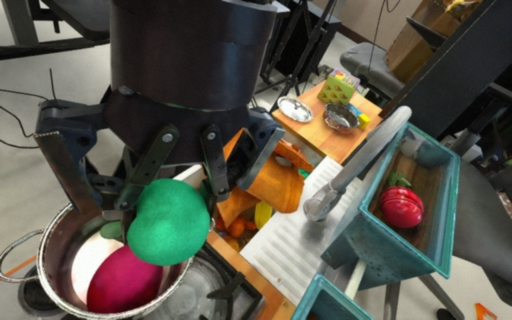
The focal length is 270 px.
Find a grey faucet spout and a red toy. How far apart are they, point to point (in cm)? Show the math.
Grey faucet spout: at (402, 115), depth ≈ 34.4 cm
Red toy: at (398, 209), depth ≈ 31.5 cm
Gap in the image plane ≈ 11.8 cm
Depth gap = 34.4 - 31.5 = 2.9 cm
Distance = sqrt(gap in the image plane^2 + depth gap^2) = sqrt(11.8^2 + 2.9^2) = 12.2 cm
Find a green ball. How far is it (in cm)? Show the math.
Location: (155, 229)
Edges: (158, 265), (182, 181)
Apparent span = sqrt((182 - 158)^2 + (265 - 181)^2) = 87 px
Actual span ≈ 6.1 cm
Depth = focal length * actual span / apparent span = 270 * 6.1 / 87 = 18.9 cm
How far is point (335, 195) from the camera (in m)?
0.365
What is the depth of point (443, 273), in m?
0.249
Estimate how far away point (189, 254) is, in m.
0.196
